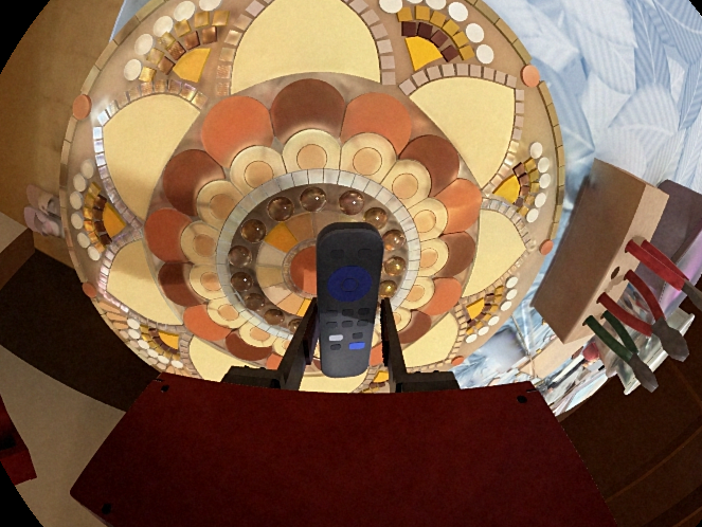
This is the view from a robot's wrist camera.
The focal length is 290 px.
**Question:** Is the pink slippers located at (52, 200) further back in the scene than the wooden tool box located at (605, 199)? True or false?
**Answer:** True.

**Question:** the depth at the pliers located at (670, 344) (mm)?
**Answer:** Around 144 mm.

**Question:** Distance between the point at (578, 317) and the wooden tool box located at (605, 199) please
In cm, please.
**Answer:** Around 13.6 cm.

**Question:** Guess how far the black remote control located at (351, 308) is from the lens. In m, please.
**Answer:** Around 0.191 m.

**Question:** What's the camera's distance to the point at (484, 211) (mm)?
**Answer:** Around 222 mm.

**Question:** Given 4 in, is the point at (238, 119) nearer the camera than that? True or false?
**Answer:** False.

